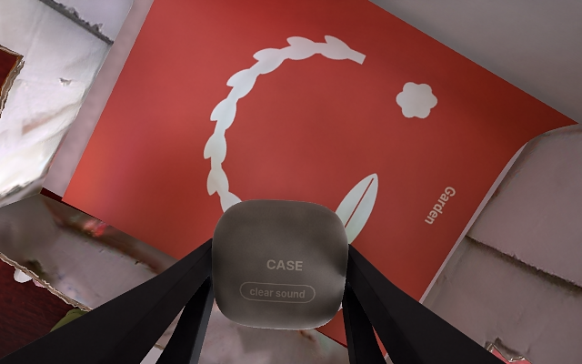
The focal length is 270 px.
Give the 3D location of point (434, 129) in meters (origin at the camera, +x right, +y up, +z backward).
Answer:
(0.098, 0.036, -0.186)

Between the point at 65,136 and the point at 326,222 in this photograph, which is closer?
the point at 326,222

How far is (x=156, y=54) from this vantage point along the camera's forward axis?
7.05 inches

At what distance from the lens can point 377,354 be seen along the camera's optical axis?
87mm

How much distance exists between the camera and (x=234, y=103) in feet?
0.602

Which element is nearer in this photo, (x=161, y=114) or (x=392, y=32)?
(x=392, y=32)

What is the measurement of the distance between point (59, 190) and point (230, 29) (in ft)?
0.530

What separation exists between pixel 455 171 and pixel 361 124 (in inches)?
2.93

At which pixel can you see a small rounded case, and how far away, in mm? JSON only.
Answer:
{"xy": [278, 248], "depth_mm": 90}

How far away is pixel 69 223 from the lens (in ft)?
0.596

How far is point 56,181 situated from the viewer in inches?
7.44

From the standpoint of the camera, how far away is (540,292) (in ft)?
0.445

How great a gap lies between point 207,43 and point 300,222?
0.487 feet

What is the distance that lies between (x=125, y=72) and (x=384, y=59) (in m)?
0.170

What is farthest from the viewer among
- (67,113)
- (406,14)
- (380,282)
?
(67,113)

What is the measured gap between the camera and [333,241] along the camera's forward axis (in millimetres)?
91

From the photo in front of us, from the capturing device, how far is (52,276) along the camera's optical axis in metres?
0.155

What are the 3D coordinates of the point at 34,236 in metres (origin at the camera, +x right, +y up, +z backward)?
(-0.154, -0.033, -0.163)
